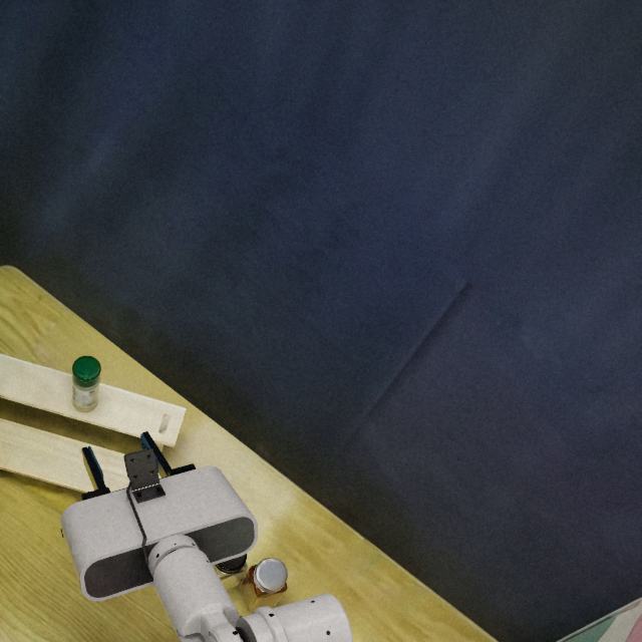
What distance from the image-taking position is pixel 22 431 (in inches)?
49.96

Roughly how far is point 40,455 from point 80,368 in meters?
0.177

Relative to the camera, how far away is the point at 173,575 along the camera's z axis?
0.771m

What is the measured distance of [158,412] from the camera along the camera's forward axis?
1.262 meters

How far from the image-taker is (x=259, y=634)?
705 millimetres

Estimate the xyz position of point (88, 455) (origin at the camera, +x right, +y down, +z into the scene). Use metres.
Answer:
(-0.238, 0.138, 0.948)

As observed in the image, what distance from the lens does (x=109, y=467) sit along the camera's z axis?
1.272 m

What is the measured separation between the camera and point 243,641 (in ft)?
2.333

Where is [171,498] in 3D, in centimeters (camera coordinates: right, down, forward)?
(-14.0, 16.5, 86.3)

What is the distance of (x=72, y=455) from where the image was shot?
126.8cm

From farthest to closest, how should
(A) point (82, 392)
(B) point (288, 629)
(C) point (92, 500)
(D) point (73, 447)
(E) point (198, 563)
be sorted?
1. (D) point (73, 447)
2. (A) point (82, 392)
3. (C) point (92, 500)
4. (E) point (198, 563)
5. (B) point (288, 629)

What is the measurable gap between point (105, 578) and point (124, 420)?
1.505 feet

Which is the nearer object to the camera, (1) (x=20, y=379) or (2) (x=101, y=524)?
(2) (x=101, y=524)

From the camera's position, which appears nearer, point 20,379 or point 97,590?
point 97,590

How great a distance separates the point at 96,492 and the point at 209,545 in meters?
0.125

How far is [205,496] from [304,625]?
0.189 meters

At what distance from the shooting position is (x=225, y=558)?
85.3 cm
